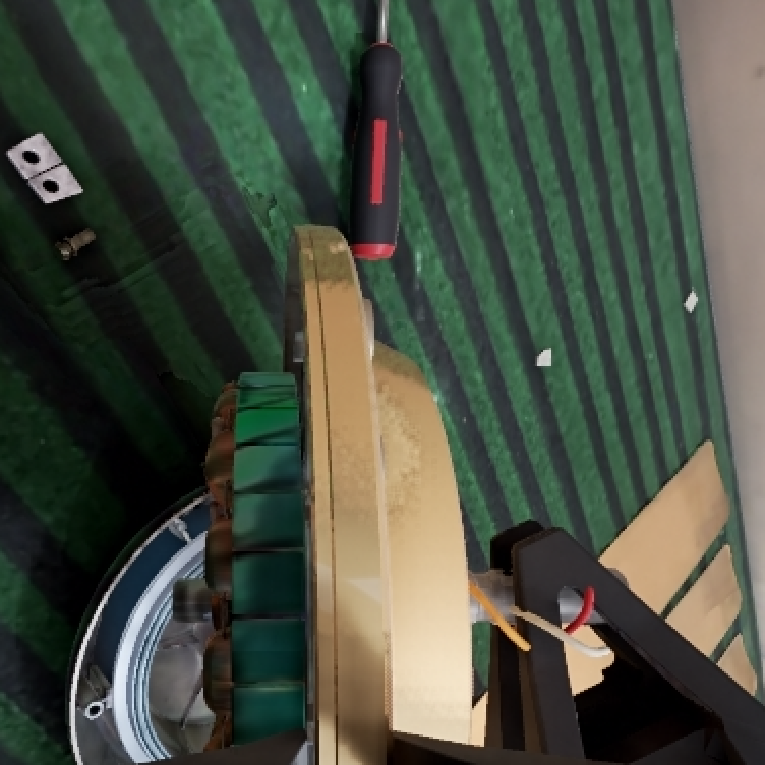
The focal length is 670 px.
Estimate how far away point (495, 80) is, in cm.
42.3
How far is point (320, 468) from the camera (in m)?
0.10
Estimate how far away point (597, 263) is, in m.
0.53
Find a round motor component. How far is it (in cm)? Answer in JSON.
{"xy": [324, 446], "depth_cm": 9.9}
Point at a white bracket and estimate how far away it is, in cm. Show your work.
Position in the image: (39, 141)
Endpoints: (28, 183), (60, 159)
Size in the image = √((60 - 28)² + (183 - 159)²) = 40 px
Physical size ≈ 1.7 cm
Distance = focal length × physical size / size in the image = 670 × 1.7 / 40 = 28.5 cm
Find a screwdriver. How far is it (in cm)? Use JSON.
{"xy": [381, 180], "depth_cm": 35.3}
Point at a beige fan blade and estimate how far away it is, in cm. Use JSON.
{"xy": [690, 523], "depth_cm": 70.4}
